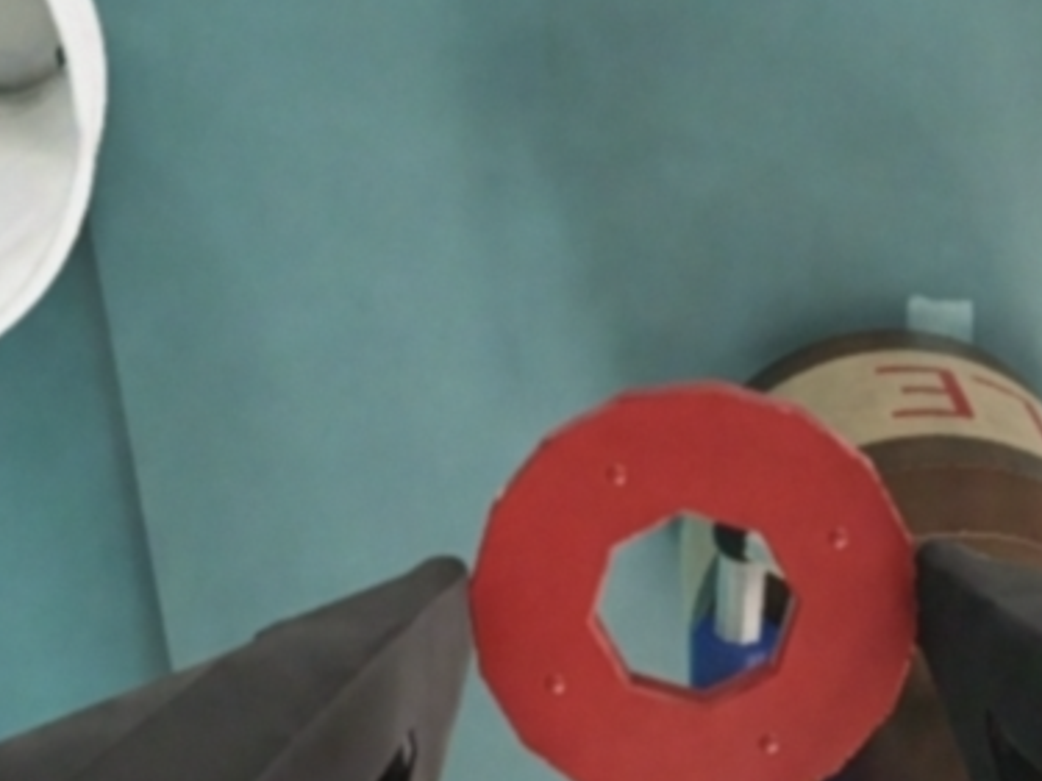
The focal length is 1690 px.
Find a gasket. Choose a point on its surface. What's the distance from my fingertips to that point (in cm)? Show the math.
Where the fingertips would meet: at (691, 564), depth: about 16.4 cm
Gasket: at (857, 601), depth: about 16.2 cm
Ahead = object depth - fingertip depth = 16.2 - 16.4 = -0.2 cm
Right of the fingertips: about 1.6 cm
Down from the fingertips: about 0.3 cm
Straight-line distance = sqrt(ahead^2 + right^2 + down^2) = sqrt((-0.2)^2 + 1.6^2 + 0.3^2) = 1.6 cm
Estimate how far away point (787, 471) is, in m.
0.159
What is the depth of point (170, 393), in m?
0.315
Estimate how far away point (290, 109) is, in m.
0.294
